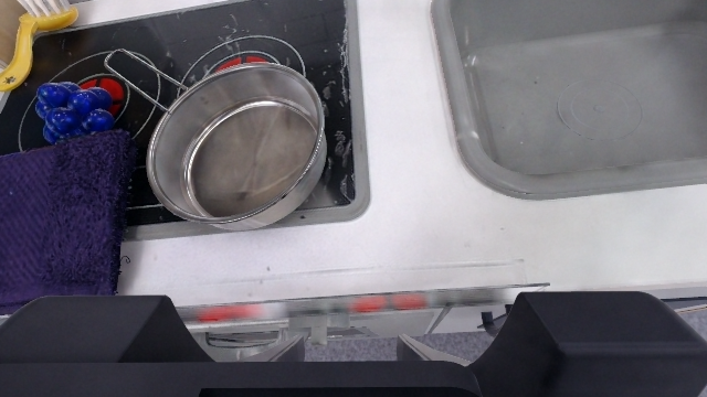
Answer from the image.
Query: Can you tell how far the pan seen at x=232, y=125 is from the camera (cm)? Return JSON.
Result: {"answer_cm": 22.5}
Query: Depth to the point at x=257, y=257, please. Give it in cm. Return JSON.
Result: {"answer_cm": 19.3}
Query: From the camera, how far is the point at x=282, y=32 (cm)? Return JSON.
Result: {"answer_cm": 25.6}
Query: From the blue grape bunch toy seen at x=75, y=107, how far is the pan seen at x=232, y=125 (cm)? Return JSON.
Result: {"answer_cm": 10.1}
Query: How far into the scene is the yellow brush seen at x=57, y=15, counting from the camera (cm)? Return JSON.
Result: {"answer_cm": 28.6}
